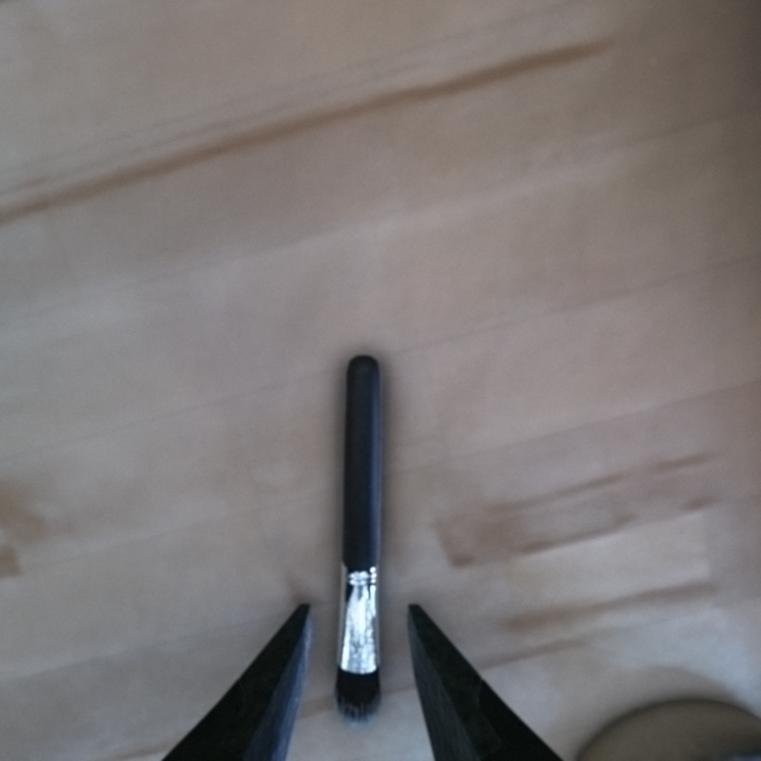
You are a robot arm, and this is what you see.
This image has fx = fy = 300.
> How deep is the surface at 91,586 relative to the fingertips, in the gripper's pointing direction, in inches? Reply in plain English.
Approximately 0.3 in.
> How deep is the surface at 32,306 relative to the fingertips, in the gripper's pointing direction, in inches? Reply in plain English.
Approximately 0.4 in.
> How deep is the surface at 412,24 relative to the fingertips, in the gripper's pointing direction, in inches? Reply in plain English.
Approximately 0.5 in.
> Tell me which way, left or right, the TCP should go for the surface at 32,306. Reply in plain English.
Left, I think.
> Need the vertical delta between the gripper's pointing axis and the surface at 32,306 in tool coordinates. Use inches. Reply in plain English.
Around 4.3 in up, I think.
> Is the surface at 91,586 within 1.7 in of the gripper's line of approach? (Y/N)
N
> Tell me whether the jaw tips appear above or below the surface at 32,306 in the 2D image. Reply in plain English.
The jaw tips appear below the surface at 32,306 in the 2D image.
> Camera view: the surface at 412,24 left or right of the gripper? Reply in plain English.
From what I can see, right.
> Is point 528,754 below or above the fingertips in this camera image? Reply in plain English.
Point 528,754 appears below the fingertips in the camera image.
